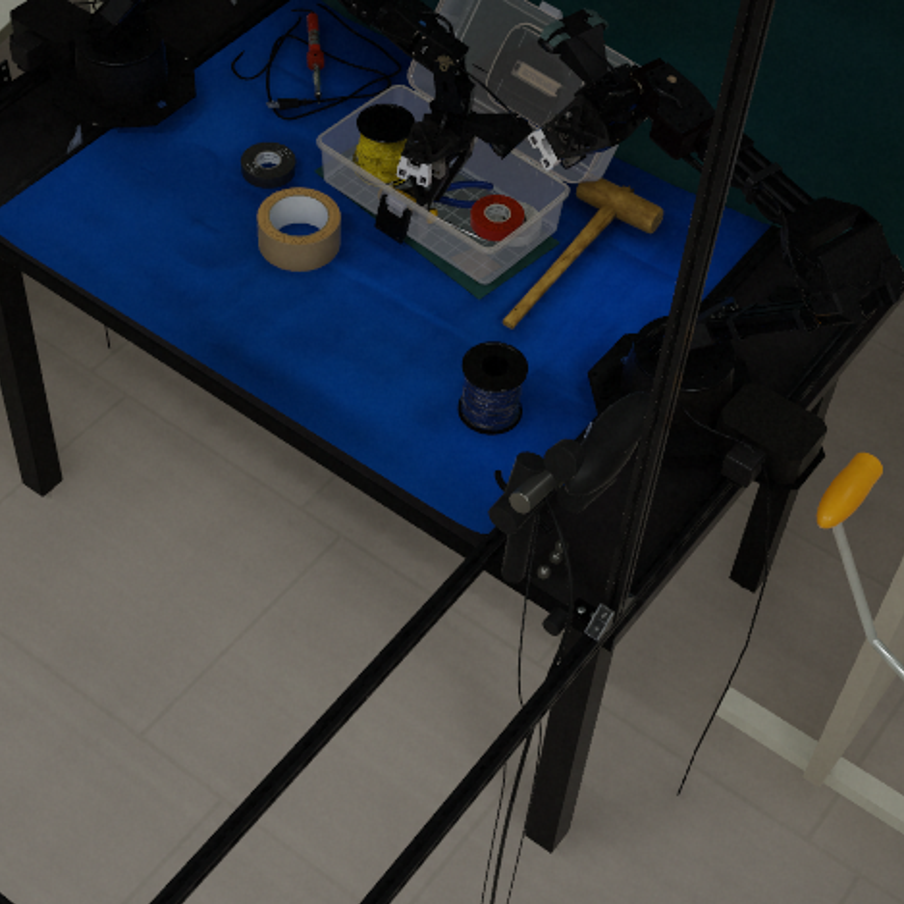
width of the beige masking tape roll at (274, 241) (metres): 0.1
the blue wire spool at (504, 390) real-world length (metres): 0.1
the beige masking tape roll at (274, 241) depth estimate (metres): 2.2
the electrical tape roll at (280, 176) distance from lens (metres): 2.3
